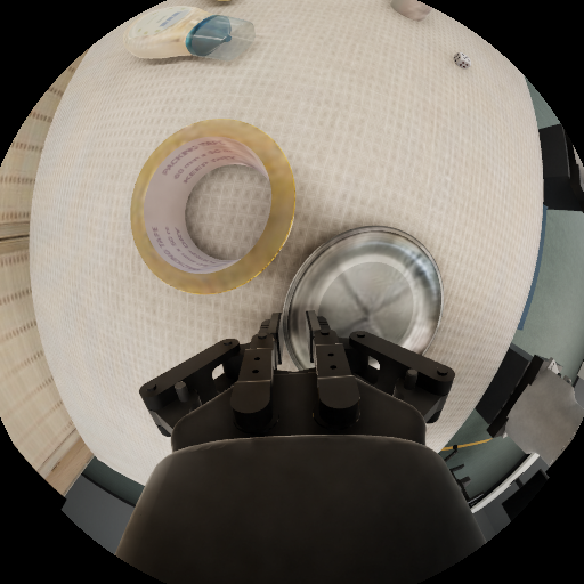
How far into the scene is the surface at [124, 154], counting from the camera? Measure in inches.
5.2 in.
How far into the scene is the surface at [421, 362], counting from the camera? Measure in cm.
7.8 cm.
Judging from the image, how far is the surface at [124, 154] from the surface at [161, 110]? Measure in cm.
5.3 cm.
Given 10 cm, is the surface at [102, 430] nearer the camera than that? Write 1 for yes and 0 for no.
0
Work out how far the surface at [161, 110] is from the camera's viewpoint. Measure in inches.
4.8 in.
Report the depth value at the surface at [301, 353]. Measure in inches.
6.4 in.
